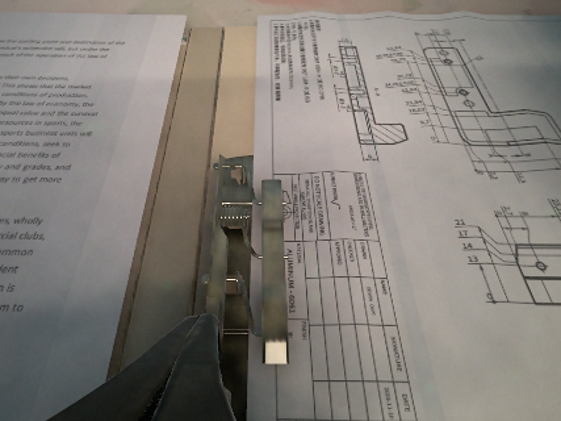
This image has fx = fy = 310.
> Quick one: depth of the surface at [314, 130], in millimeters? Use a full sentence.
The depth of the surface at [314, 130] is 139mm.
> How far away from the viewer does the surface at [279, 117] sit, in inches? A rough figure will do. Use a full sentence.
In camera coordinates, the surface at [279, 117] has a depth of 6in.
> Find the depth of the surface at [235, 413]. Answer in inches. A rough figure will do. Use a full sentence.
Looking through the camera, the surface at [235, 413] is about 3in away.
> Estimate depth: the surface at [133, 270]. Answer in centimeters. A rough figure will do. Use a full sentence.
Seen from the camera, the surface at [133, 270] lies at a depth of 11cm.
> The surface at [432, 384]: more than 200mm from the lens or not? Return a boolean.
false
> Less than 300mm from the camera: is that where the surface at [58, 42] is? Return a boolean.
true
